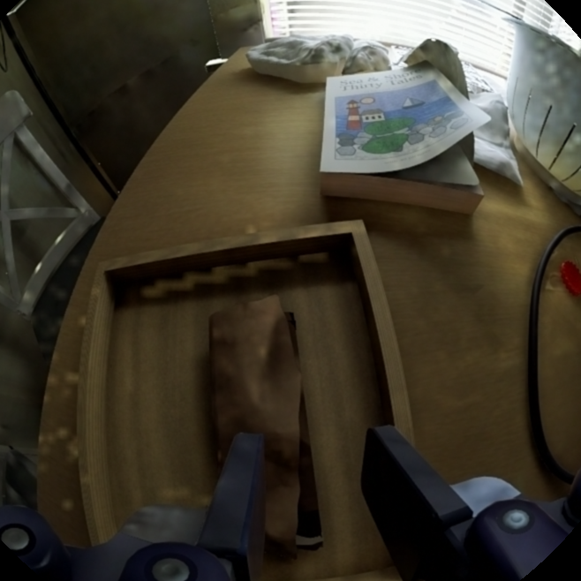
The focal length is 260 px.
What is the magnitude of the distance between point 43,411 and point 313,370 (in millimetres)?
206

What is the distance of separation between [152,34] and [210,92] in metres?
0.449

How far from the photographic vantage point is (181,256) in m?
0.139

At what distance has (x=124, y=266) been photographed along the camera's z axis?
140 mm

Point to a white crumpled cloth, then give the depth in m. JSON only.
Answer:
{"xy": [365, 55], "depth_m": 0.254}

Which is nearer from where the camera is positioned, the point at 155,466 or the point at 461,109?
the point at 155,466

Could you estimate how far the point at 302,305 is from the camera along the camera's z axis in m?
0.140

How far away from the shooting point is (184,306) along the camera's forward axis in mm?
144

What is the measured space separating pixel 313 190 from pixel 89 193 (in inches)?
41.62

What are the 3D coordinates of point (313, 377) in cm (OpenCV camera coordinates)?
(1.1, 4.2, 12.4)

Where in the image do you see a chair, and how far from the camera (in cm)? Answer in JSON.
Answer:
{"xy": [46, 311], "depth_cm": 43.9}

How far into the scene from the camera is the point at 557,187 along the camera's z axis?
17.4 centimetres

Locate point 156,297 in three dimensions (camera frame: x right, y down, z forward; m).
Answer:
(-0.082, 0.005, 0.148)

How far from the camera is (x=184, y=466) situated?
0.348 ft

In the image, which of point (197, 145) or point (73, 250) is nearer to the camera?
point (197, 145)

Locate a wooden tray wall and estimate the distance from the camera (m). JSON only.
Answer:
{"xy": [207, 257], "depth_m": 0.143}

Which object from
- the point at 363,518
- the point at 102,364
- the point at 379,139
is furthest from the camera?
the point at 379,139

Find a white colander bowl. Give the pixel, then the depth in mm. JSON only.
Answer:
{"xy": [518, 98], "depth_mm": 148}

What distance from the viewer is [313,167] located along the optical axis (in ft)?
0.649

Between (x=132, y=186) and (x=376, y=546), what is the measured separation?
1.076 feet

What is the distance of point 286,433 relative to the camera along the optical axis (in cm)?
9.4
